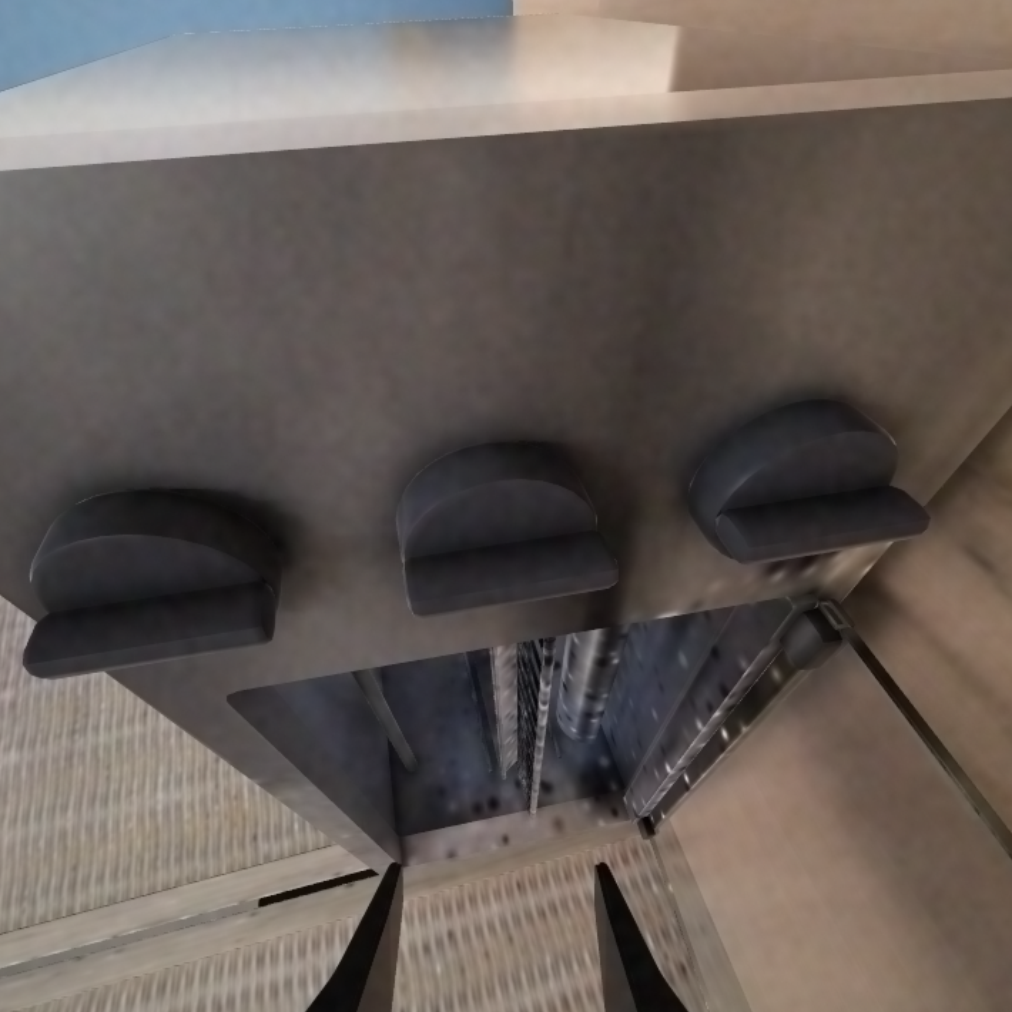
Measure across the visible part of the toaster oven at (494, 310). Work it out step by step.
Real size: about 44.2 cm
Opposite edges: (469, 857), (509, 16)
Apparent size = sqrt((509 - 469)^2 + (857 - 16)^2) = 842 px
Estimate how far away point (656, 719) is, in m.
0.280
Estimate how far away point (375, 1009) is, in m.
0.099
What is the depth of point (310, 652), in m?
0.120
